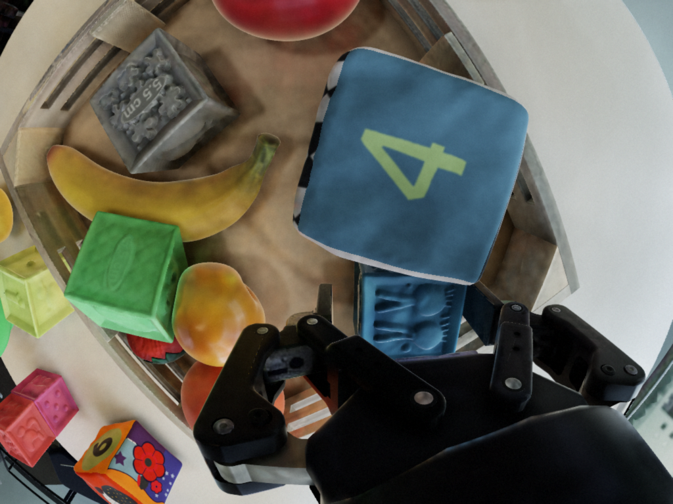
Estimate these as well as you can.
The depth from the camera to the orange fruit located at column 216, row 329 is one hundred forty-seven millimetres.
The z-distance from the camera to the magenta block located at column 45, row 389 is two hundred fourteen millimetres.
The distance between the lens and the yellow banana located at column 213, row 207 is one hundred fifty-six millimetres.
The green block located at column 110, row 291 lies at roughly one hundred twenty-six millimetres from the camera.
